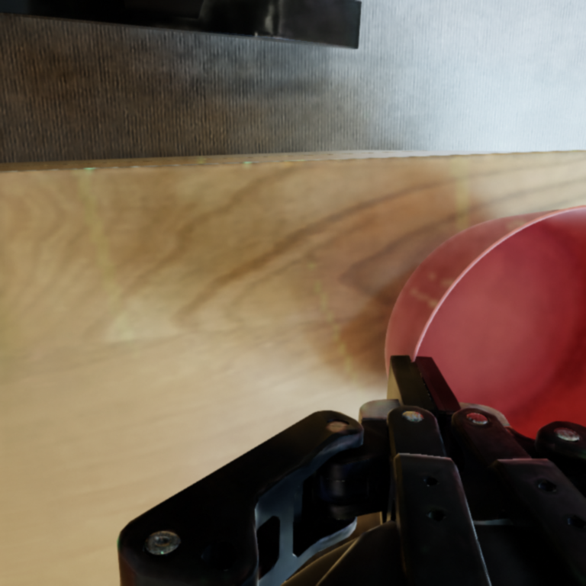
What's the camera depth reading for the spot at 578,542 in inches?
3.1 inches
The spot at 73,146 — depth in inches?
33.9 inches
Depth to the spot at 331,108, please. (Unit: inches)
37.1 inches
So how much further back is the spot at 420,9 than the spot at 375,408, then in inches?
31.3 inches
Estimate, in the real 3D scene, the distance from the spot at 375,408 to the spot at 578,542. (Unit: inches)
2.4 inches
